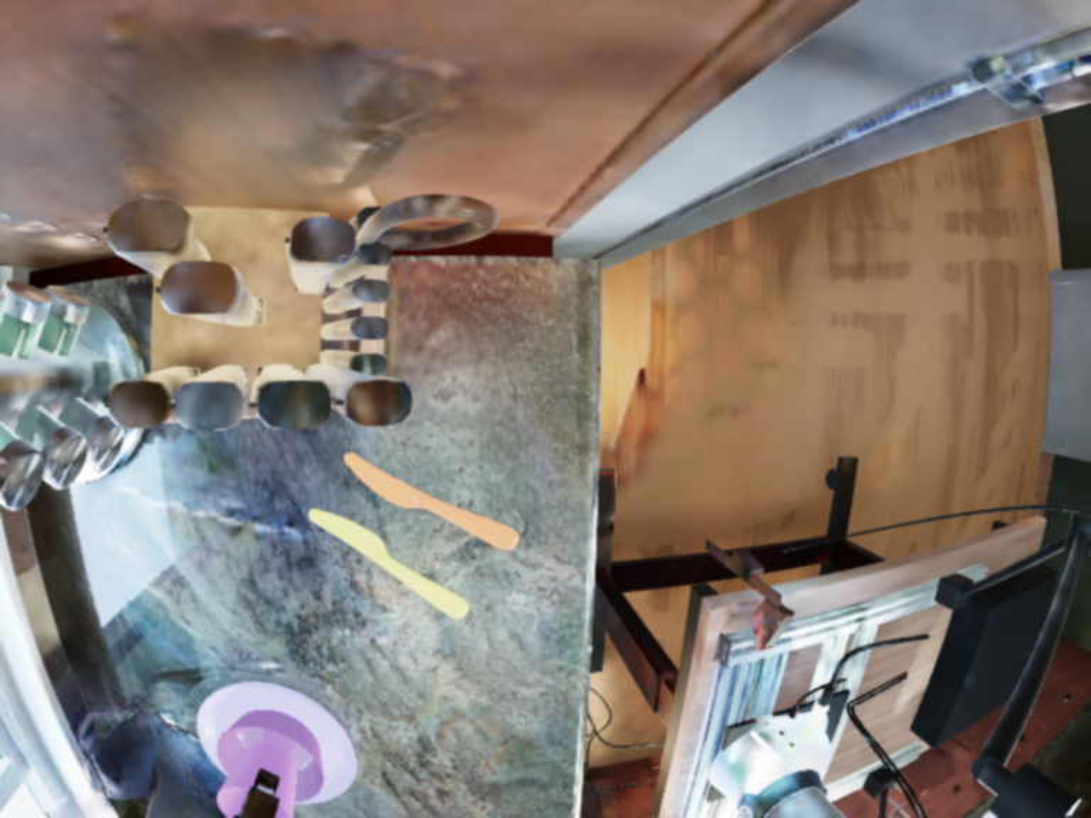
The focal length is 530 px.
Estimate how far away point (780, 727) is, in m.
0.664
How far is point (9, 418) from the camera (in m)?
0.232
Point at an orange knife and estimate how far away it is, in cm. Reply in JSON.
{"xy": [402, 490], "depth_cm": 44.6}
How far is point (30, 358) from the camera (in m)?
0.262
